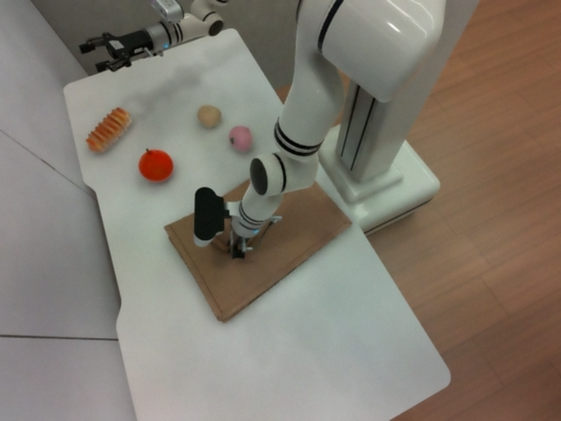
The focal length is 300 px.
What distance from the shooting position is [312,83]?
284 mm

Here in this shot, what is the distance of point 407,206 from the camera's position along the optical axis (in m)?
1.268

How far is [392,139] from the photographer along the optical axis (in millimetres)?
1022

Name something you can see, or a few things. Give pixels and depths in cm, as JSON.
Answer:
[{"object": "pink peach", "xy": [235, 137], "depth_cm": 79.8}, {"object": "red orange fruit", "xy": [157, 160], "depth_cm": 76.3}, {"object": "orange ridged bread roll", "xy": [111, 126], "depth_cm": 85.9}]

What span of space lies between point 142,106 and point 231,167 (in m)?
0.368

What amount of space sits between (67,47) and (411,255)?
174.2 cm

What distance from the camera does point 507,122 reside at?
1751 millimetres

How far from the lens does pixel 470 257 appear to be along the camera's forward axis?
144.1cm

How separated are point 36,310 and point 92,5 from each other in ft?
3.947

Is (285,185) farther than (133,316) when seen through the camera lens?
No

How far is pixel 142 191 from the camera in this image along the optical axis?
0.811 metres

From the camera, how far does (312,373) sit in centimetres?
61.8

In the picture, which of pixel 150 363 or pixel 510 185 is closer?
pixel 150 363

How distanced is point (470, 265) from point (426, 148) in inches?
26.46

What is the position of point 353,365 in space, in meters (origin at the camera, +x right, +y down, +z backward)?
(0.149, 0.316, -0.622)

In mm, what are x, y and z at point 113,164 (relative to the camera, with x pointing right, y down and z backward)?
(-466, -127, -849)

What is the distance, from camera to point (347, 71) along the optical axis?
252mm

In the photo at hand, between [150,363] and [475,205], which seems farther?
[475,205]
